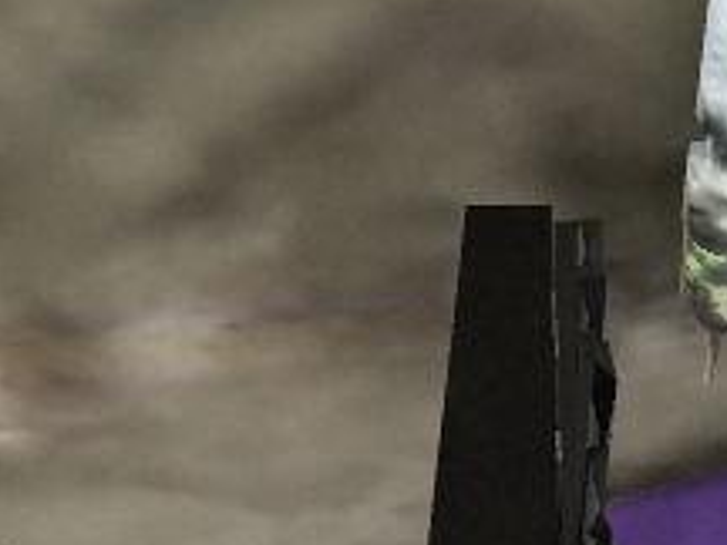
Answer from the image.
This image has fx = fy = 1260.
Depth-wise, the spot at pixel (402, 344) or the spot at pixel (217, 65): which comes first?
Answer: the spot at pixel (217, 65)
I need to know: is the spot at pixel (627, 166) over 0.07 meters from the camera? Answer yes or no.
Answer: yes
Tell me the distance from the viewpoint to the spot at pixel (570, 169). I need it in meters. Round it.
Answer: approx. 0.10 meters
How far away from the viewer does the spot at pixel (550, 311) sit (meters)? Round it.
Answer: approx. 0.08 meters
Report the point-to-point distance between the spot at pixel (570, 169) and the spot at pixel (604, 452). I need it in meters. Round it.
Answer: approx. 0.03 meters
